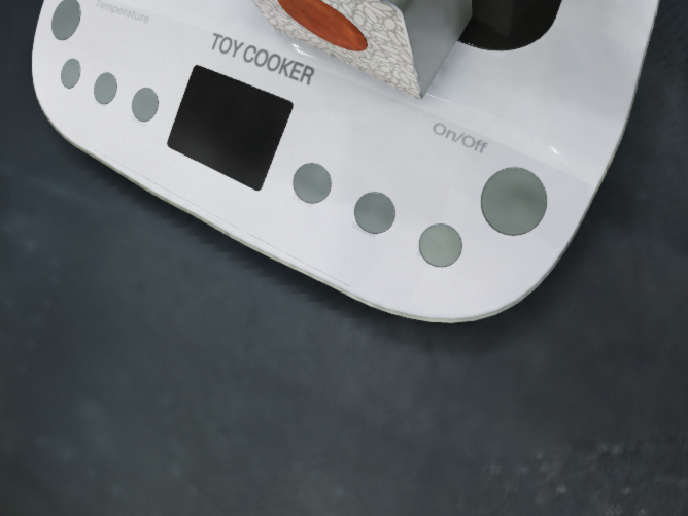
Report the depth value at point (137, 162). About 123mm from the camera.
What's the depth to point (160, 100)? That's 118mm.
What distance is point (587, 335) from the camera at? It's roughly 121mm from the lens.
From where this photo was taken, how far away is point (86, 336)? It's 144mm away.
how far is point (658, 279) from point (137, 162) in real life I get 132mm.
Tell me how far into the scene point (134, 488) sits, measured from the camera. Maybe 136mm.
